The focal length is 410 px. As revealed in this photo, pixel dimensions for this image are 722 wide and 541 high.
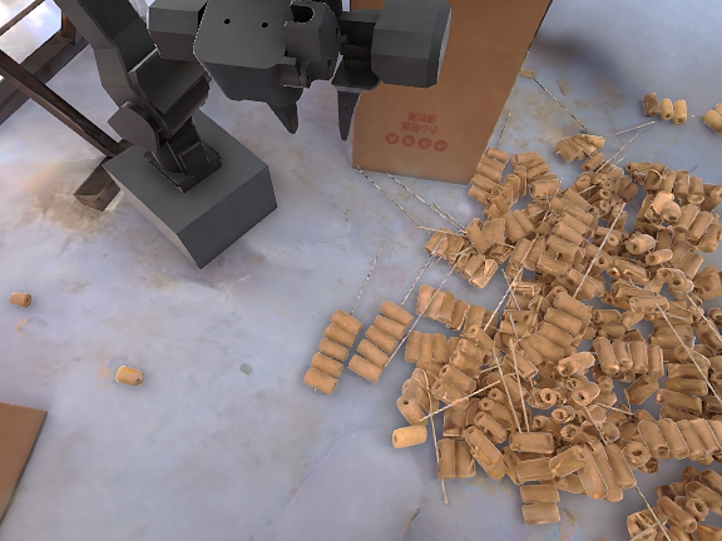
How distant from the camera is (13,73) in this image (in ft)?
1.731

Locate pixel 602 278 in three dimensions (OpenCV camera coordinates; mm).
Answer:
(345, 12, 577)

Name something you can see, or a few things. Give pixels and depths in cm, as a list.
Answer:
- brown cylinder [651, 100]: 73.7 cm

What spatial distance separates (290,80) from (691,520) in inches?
21.74

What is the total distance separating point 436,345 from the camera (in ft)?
1.709

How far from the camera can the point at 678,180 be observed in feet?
1.935

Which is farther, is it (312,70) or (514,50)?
(514,50)

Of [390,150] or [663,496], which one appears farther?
[390,150]

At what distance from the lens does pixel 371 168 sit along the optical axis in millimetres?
651

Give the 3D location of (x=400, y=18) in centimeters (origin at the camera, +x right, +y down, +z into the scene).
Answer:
(2.3, -14.6, 23.8)

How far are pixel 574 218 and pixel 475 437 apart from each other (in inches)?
12.72

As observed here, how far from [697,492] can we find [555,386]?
17.1cm

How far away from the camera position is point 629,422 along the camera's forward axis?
0.498 m

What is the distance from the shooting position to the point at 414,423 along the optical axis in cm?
48.3

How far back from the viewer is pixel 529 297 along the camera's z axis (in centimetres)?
54.9

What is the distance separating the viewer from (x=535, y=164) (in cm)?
63.7

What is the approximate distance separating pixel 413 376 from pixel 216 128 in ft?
1.339

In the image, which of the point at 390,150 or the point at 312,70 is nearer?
the point at 312,70
